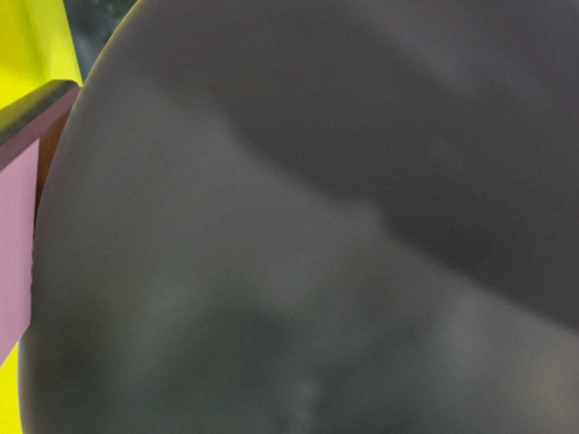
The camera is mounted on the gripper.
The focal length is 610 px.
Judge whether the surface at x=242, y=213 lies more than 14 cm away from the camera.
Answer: no
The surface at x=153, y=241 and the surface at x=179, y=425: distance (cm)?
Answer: Looks like 2 cm.
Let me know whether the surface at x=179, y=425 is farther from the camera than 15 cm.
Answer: no
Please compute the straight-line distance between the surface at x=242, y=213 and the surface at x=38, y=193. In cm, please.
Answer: That's roughly 3 cm.
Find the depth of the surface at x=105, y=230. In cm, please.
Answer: Approximately 6 cm.
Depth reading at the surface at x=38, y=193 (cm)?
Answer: The surface at x=38, y=193 sits about 7 cm away.
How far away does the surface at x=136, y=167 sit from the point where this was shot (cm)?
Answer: It's about 6 cm away.
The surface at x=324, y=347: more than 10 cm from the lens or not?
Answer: no
